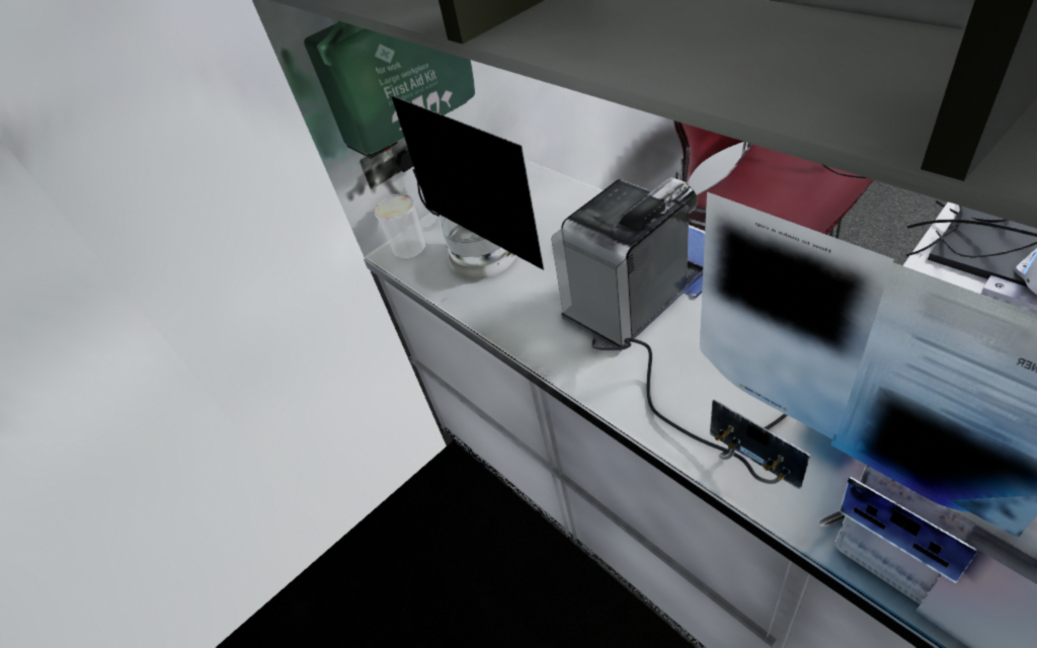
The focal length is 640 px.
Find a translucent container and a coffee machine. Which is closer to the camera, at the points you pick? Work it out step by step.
Translucent container: at (392, 209), depth ~ 160.7 cm
Coffee machine: at (630, 244), depth ~ 119.1 cm
Depths: 119.1 < 160.7
Answer: coffee machine
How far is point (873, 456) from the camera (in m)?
0.743
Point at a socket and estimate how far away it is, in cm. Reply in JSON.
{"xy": [928, 541], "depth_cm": 76.4}
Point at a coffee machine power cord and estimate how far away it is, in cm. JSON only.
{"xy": [698, 438], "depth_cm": 113.2}
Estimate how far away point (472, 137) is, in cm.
96.3
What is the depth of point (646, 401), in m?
1.234
